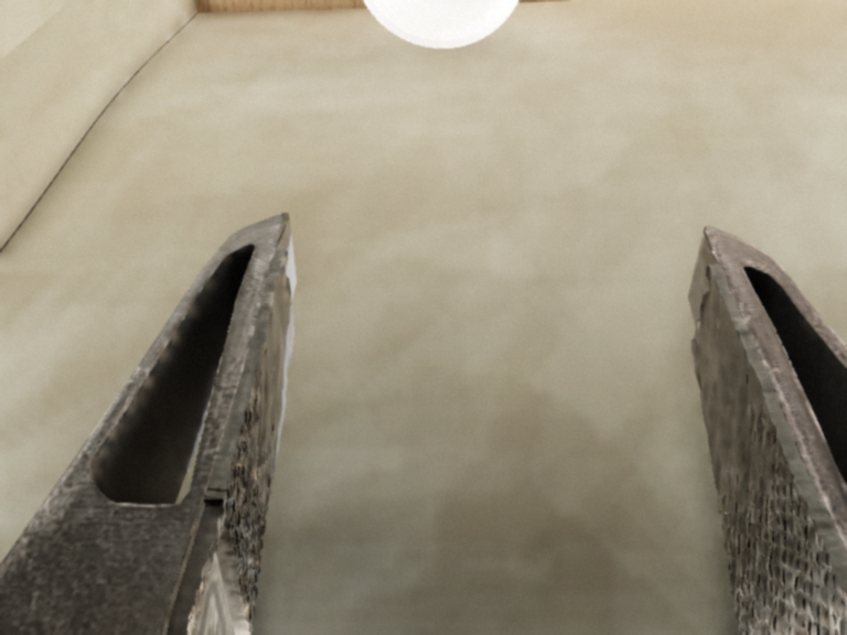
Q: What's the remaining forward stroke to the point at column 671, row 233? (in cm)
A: 4.8
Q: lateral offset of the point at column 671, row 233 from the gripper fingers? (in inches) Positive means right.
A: 1.4
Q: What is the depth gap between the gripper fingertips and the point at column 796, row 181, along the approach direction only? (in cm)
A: 6.6
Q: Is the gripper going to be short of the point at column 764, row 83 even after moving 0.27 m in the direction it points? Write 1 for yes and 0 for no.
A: 0
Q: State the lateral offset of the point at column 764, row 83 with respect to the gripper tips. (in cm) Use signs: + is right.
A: 7.1
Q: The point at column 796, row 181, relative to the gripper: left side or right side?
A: right
